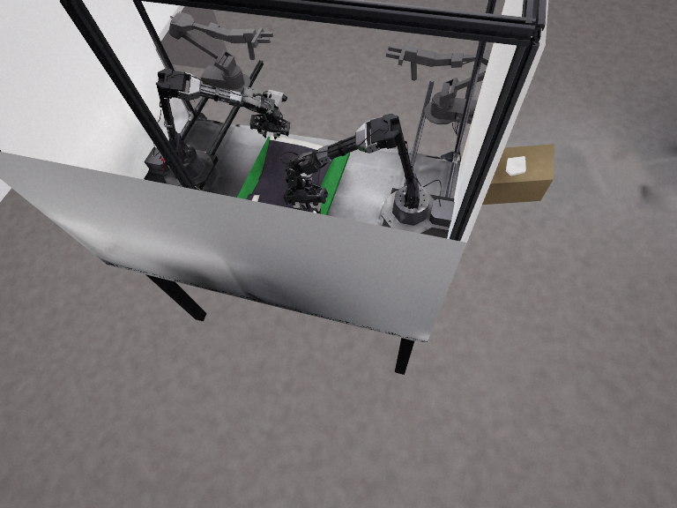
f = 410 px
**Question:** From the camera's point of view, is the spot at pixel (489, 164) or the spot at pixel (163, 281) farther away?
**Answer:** My answer is the spot at pixel (163, 281).

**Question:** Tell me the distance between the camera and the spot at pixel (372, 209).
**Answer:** The camera is 158 centimetres from the spot at pixel (372, 209).

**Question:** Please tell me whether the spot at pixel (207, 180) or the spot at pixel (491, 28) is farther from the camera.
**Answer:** Looks like the spot at pixel (207, 180).

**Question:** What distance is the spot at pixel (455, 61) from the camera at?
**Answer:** 152 centimetres, roughly.

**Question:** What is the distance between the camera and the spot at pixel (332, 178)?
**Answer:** 158 centimetres or so.

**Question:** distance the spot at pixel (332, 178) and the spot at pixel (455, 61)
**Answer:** I get 63 centimetres.

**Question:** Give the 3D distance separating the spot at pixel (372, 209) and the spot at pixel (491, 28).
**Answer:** Estimated: 116 centimetres.

